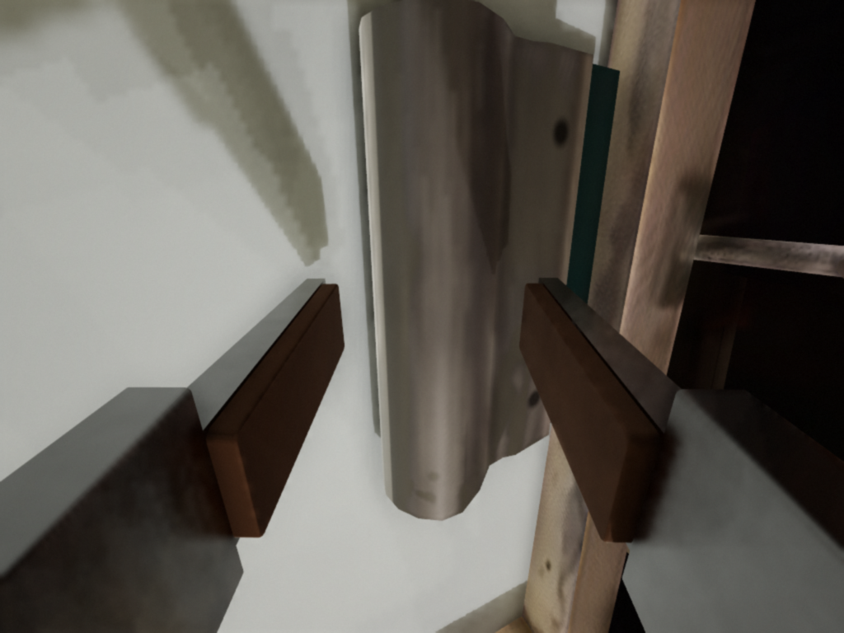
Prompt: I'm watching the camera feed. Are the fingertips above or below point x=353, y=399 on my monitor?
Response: above

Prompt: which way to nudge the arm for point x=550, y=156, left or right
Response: right

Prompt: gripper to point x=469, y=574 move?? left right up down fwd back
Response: 0.017 m right; 0.135 m down; 0.035 m forward

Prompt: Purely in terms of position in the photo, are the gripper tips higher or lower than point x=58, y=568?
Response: higher

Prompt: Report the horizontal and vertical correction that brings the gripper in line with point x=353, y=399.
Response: 0.023 m left; 0.035 m down

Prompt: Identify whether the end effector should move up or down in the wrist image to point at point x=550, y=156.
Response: up

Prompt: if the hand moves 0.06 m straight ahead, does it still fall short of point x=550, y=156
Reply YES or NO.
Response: NO

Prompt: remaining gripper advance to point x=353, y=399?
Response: 0.019 m

